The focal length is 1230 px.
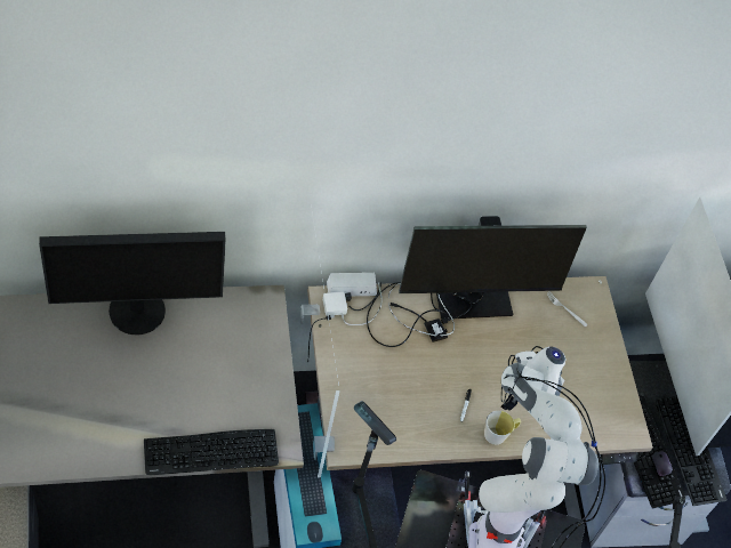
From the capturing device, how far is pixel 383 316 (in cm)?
459.2

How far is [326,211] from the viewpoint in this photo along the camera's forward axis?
172.07 inches

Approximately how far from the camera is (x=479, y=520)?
13.218 feet

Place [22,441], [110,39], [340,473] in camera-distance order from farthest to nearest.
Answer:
[340,473] > [22,441] > [110,39]

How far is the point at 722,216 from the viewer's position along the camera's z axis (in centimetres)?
471.7

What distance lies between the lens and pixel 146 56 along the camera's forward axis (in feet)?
11.900

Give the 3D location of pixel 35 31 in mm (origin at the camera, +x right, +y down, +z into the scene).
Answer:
(-931, -686, 3490)

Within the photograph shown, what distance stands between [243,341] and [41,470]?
2.740 ft

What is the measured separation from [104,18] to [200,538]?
2.201 meters

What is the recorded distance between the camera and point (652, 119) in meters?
4.172

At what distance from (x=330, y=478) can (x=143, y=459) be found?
0.667m

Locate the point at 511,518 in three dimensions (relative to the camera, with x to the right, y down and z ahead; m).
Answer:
(0.454, 0.764, 3.849)

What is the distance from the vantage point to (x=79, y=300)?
14.042 feet

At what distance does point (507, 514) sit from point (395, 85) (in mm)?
1387

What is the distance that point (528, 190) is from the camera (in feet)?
14.491

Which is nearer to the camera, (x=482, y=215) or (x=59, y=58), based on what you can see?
(x=59, y=58)

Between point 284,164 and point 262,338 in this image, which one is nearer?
point 284,164
